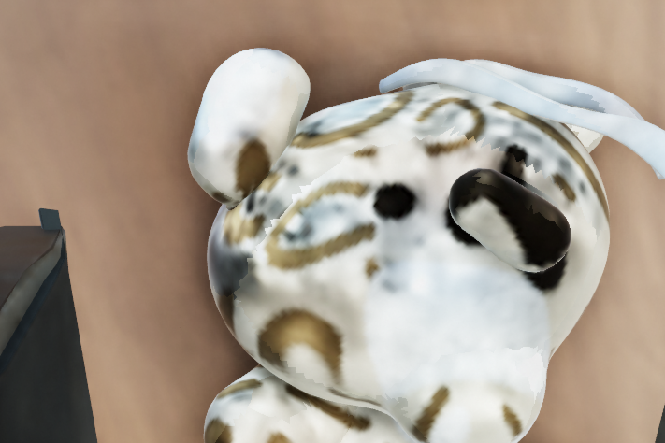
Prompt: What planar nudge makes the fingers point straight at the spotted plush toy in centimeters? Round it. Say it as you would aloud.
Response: Zero centimetres to the left / one centimetre up.

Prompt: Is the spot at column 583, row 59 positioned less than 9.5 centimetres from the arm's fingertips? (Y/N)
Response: Y.

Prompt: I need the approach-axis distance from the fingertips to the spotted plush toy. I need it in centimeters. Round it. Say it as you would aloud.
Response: One centimetre.

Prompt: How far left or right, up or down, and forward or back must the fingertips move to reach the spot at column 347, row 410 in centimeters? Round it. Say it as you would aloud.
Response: Zero centimetres to the left / two centimetres down / two centimetres forward.

